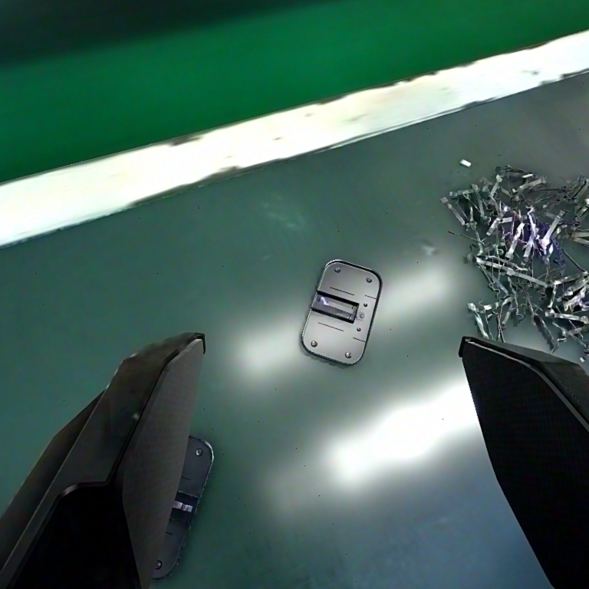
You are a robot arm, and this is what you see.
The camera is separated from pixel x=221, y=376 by 26 centimeters.
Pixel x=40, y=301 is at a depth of 27 centimeters.
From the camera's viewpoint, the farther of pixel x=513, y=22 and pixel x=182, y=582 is pixel x=513, y=22.
